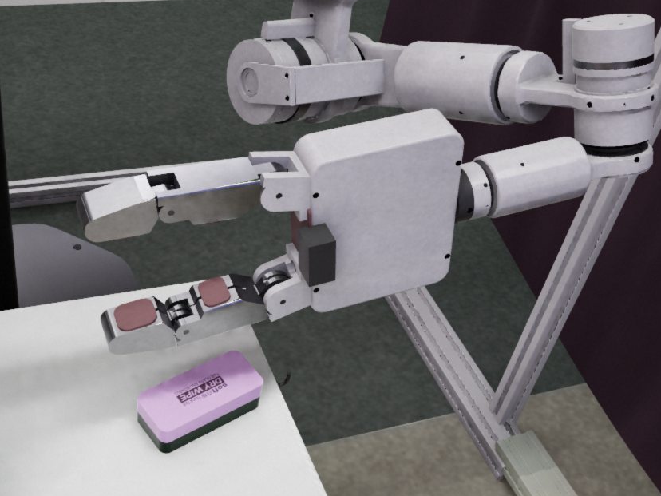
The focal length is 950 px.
the whiteboard eraser at <160, 418> camera distance ... 31.4 in
camera-to-pixel <264, 316> distance ... 30.2 in
nearest to cam (pixel <195, 335>|pixel <65, 330>) ... pixel <195, 335>
pixel <336, 393> depth from viewpoint ... 67.2 in
pixel <298, 1> vs pixel <2, 439> farther ... pixel <298, 1>
viewer distance to pixel <17, 226> ... 59.5 in
